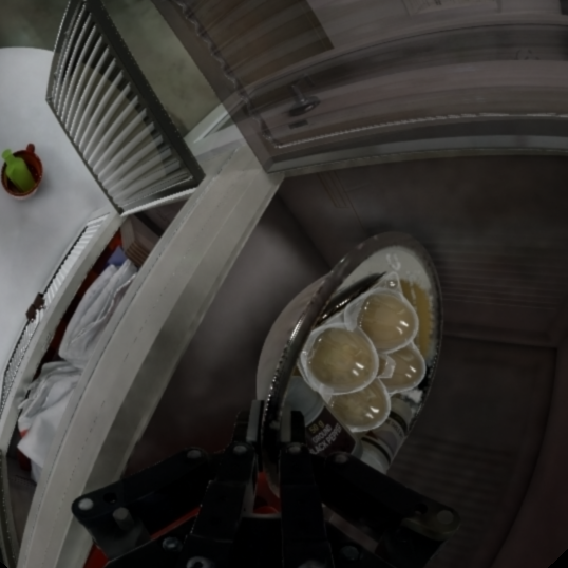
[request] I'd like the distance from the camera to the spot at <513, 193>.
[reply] That's 117 millimetres.
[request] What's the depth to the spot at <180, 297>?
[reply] Approximately 110 millimetres.
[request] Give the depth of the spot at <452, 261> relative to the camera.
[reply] I'd estimate 196 millimetres.
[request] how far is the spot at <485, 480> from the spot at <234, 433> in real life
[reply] Estimated: 284 millimetres.
